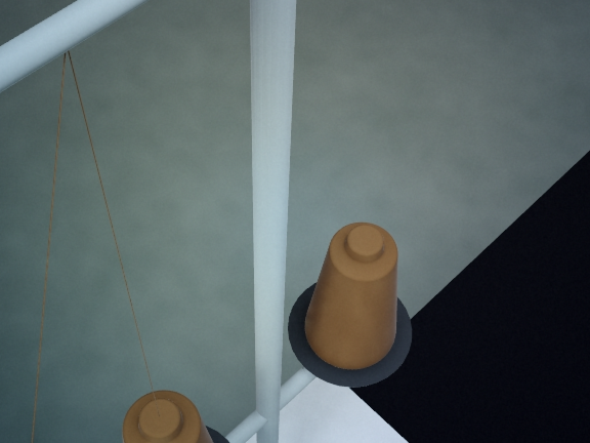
Q1. As seen in the photo, which lies farther from the camera: pixel column 350, row 350 or pixel column 437, row 426?
A1. The more distant is pixel column 437, row 426.

Q2. Could you work out the distance between the brown thread cone near column 349, row 277 and pixel column 519, row 294? A rough figure will do.
A2. It's about 1.3 m.

Q3. Between pixel column 519, row 294 and the brown thread cone near column 349, row 277, what's closest to the camera?
A3. The brown thread cone near column 349, row 277.

Q4. please estimate depth for pixel column 584, row 328
A rough figure will do.
A4. Approximately 1.7 m.

